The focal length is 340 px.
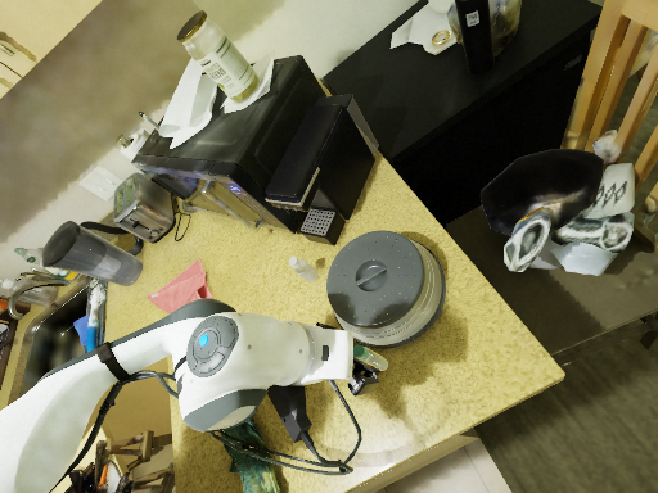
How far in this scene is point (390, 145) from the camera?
99.3 centimetres

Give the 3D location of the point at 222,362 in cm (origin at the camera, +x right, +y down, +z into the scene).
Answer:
(-11.3, 12.4, 36.5)

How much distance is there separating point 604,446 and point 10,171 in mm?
2205

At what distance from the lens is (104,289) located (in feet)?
4.333

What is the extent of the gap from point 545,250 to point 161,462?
2.173 metres

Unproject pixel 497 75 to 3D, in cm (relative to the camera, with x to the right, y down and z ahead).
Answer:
(45.4, -46.1, 91.8)

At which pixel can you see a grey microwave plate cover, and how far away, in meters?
(364, 271), 0.735 meters

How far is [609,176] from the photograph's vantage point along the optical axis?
77.6 cm

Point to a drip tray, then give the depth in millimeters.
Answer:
(319, 225), 876 millimeters

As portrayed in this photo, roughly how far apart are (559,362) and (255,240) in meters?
1.033

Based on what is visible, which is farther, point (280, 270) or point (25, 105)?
point (25, 105)

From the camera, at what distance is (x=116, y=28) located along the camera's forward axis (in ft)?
3.360

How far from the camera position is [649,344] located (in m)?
1.116

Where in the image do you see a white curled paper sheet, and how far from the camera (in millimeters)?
(194, 116), 952 millimeters

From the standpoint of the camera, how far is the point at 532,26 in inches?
36.87

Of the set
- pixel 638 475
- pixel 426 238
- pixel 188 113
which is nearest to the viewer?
pixel 426 238

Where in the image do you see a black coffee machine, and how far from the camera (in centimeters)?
(339,144), 81.4 centimeters

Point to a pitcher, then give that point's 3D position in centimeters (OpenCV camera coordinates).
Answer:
(88, 258), at (-79.5, 4.0, 112.7)

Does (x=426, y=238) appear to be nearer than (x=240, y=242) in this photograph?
Yes

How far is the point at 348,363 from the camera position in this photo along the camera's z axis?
17.68 inches

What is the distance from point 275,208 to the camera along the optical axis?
2.845ft

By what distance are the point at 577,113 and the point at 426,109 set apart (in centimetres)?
37.3
